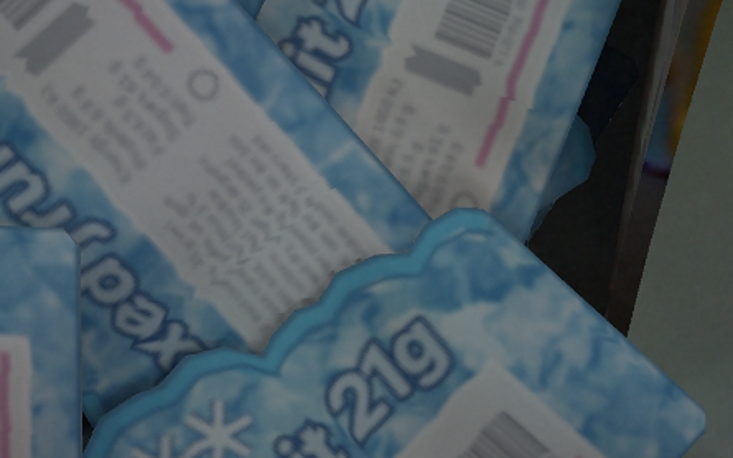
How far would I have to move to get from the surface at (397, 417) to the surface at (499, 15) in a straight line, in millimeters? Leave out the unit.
79
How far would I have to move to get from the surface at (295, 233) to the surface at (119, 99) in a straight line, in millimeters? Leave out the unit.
39
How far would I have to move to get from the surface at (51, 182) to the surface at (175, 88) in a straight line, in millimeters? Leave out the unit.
28
